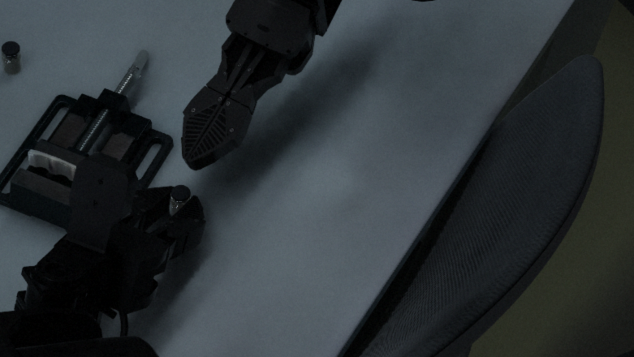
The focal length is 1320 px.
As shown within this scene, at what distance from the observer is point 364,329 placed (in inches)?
62.37

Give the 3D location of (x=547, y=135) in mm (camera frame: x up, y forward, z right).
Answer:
(43, 1305, 228)

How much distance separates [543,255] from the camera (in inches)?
46.07

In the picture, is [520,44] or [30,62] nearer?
[30,62]

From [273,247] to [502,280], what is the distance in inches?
10.39

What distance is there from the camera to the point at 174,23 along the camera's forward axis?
1.47 meters

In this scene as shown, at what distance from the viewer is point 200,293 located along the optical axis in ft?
4.14

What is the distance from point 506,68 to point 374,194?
24.4 centimetres

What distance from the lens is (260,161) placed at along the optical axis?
1366 millimetres

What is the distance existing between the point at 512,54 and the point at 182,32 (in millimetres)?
375

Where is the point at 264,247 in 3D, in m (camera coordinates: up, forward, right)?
(-0.069, 1.302, -0.052)

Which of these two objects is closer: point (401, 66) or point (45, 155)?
point (45, 155)

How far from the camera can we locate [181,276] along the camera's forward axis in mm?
1271

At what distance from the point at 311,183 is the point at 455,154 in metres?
0.16

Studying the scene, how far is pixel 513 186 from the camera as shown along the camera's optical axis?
4.250 feet

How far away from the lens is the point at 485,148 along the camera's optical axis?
143.5cm
